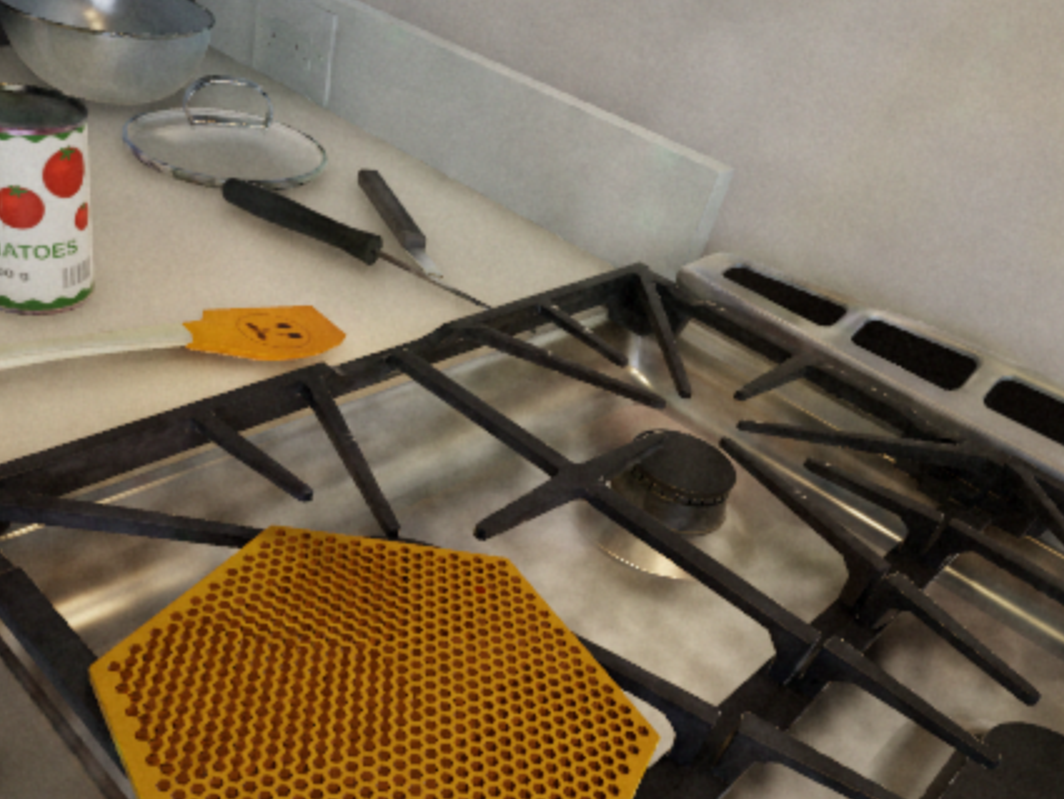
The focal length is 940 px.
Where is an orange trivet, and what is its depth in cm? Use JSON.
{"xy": [409, 765], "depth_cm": 30.5}
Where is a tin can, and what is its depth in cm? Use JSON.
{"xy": [38, 269], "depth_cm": 55.2}
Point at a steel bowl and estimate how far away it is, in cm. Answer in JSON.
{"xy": [106, 26], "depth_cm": 94.3}
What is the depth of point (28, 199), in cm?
52.4
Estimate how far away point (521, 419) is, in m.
0.63
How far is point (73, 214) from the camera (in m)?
0.55
